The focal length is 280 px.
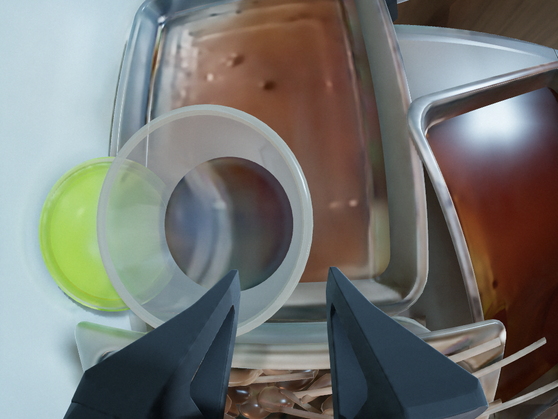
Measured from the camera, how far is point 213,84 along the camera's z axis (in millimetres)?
259

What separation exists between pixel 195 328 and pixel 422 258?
7.12 inches

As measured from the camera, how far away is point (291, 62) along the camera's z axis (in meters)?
0.25

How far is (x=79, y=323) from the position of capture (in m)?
0.16

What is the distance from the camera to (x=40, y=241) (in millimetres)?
160

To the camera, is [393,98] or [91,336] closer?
[91,336]

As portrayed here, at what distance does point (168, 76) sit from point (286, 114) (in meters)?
0.14

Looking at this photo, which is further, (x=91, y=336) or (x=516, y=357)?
(x=91, y=336)

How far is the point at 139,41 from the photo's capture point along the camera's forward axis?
0.25 meters

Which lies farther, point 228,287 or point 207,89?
point 207,89

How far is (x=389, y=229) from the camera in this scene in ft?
0.75

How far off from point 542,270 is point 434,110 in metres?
0.21

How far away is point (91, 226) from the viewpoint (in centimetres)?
19.5

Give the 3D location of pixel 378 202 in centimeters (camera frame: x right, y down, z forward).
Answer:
(8.7, -0.6, 23.2)

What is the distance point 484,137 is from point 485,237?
0.10 metres

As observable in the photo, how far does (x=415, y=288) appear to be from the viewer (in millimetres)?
191

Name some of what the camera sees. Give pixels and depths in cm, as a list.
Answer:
- clear plastic cup (210, 168): 21.7 cm

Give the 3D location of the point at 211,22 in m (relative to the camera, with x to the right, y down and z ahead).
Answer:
(-0.078, -0.216, 0.266)
